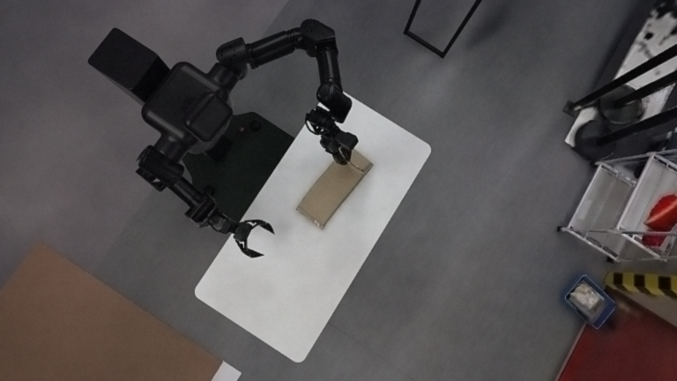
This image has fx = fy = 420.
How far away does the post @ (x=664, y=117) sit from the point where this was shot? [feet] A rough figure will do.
8 ft
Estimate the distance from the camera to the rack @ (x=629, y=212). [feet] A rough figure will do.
8 ft
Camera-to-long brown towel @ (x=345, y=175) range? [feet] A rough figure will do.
7 ft
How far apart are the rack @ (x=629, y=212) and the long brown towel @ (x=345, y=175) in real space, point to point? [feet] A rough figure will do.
6 ft
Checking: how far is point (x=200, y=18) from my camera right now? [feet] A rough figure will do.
10 ft
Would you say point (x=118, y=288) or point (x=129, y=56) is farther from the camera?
point (x=118, y=288)
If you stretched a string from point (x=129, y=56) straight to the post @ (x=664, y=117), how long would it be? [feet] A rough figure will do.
9 ft
